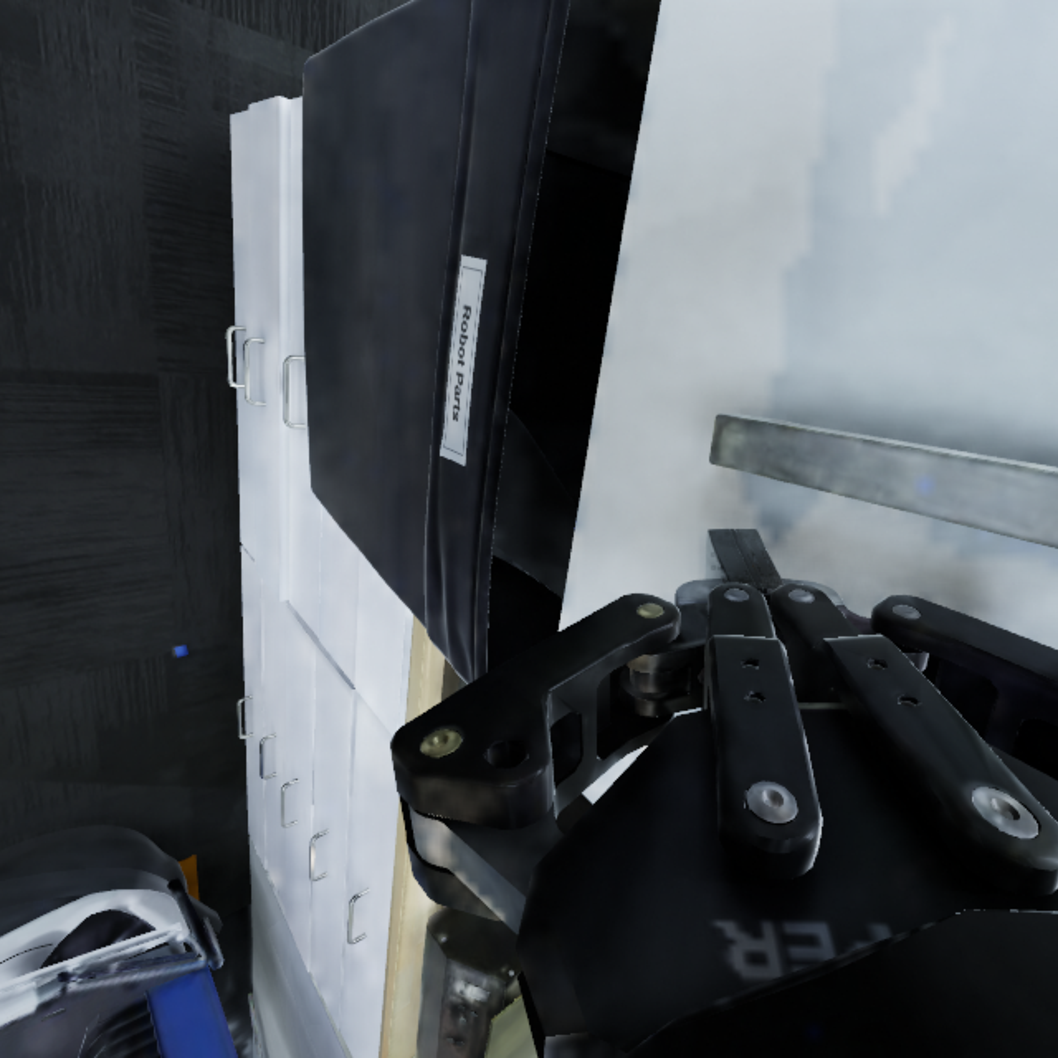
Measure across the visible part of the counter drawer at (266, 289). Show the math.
True span: about 75.8 cm
Edges: (265, 583), (268, 99)
Span in pixels = sqrt((268 - 265)^2 + (583 - 99)^2) = 484 px
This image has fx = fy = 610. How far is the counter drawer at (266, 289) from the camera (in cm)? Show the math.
Depth = focal length * true span / span in pixels = 610 * 75.8 / 484 = 95.5 cm
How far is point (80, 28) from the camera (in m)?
0.93
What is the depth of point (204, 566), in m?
1.32
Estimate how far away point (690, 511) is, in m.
0.20
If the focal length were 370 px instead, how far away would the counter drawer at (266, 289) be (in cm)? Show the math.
Depth = focal length * true span / span in pixels = 370 * 75.8 / 484 = 57.9 cm
